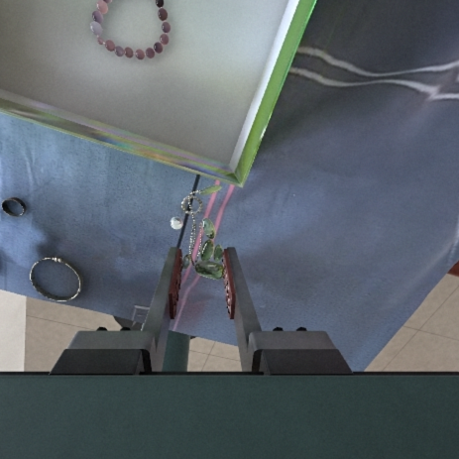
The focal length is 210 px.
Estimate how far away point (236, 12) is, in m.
0.166
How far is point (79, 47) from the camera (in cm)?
17.4
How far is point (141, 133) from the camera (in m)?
0.197
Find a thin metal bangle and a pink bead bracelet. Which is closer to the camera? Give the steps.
Thin metal bangle: pixel (53, 297), depth ≈ 25.9 cm
Pink bead bracelet: pixel (165, 28), depth ≈ 16.3 cm
Comparison: 16.3 < 25.9
Closer to the camera: pink bead bracelet
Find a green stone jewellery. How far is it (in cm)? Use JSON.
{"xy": [213, 273], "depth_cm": 12.6}
